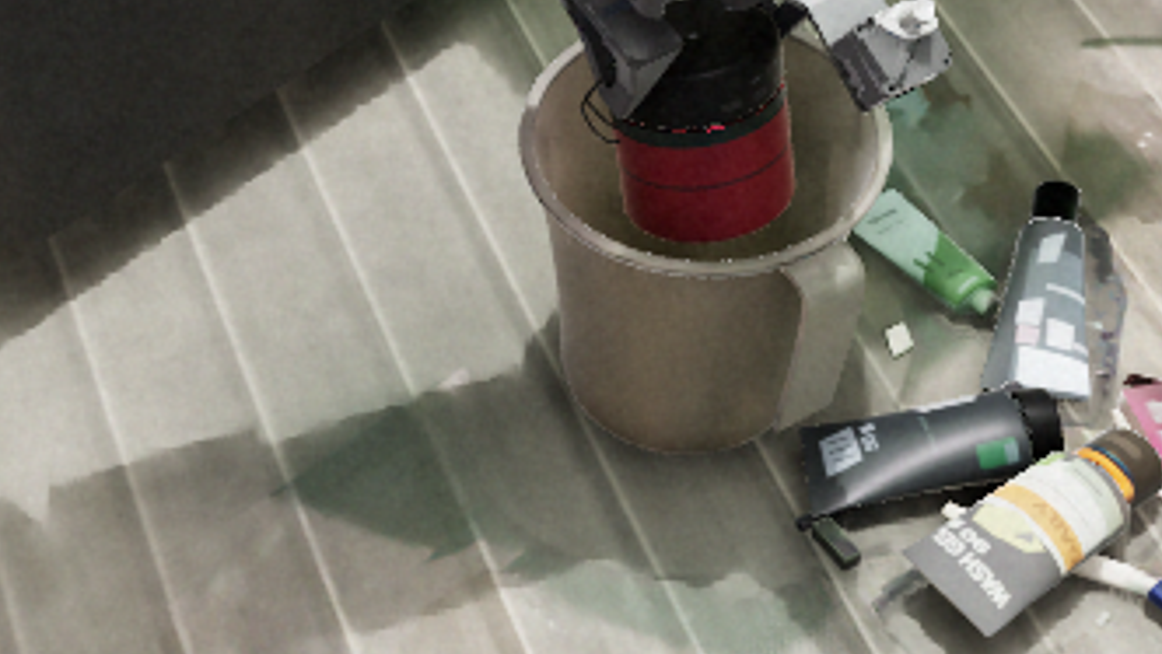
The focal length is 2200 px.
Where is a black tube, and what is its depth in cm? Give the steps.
Location: (988, 445)
Edges: (805, 473), (1028, 429)
Size in the image = √((1028 − 805)² + (473 − 429)²) = 227 px
True size ≈ 9.1 cm
Depth = focal length × true size / size in the image = 2200 × 9.1 / 227 = 88.2 cm
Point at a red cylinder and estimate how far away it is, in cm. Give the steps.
Location: (666, 194)
Edges: (620, 182), (792, 157)
Size in the image = √((792 − 620)² + (182 − 157)²) = 174 px
True size ≈ 6.5 cm
Depth = focal length × true size / size in the image = 2200 × 6.5 / 174 = 82.2 cm
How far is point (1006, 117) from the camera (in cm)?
104.4
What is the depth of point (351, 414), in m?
0.971
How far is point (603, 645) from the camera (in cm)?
88.9
